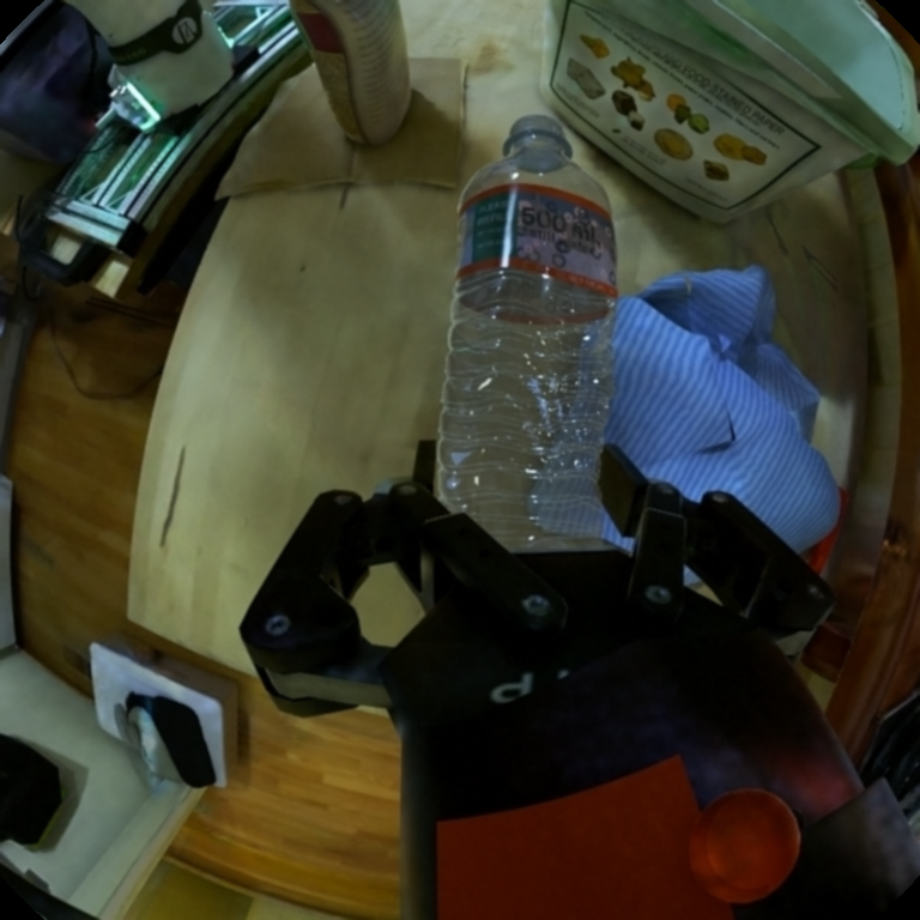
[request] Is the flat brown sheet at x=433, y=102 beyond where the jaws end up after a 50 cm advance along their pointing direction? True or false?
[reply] false
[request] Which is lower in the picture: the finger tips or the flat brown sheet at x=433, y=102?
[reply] the finger tips
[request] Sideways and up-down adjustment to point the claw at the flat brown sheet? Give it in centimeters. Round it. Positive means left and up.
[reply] (4, 23)
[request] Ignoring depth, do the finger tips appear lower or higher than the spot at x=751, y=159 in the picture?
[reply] lower
